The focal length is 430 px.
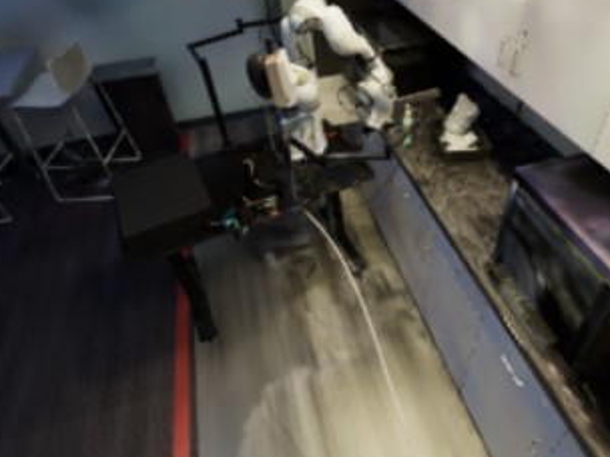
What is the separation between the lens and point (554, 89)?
1241 millimetres

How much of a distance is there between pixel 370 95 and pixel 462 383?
1339mm

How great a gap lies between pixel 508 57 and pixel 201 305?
75.35 inches

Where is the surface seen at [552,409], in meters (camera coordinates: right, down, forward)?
(0.733, 0.521, 1.232)

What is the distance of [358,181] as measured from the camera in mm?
2017

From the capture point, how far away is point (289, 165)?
179.7cm

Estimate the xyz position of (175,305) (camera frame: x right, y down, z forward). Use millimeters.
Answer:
(-705, 415, 2624)

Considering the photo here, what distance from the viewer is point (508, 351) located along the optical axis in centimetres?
141.7

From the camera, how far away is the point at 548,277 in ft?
3.915

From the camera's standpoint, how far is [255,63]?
55.58 inches

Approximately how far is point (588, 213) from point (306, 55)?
4.080 ft

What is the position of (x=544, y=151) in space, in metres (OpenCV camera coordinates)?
(1.082, -0.356, 1.804)

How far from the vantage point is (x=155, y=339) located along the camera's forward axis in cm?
248.4

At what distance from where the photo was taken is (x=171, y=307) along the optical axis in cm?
261.8

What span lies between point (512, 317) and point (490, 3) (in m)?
1.112

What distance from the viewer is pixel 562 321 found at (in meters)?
1.181
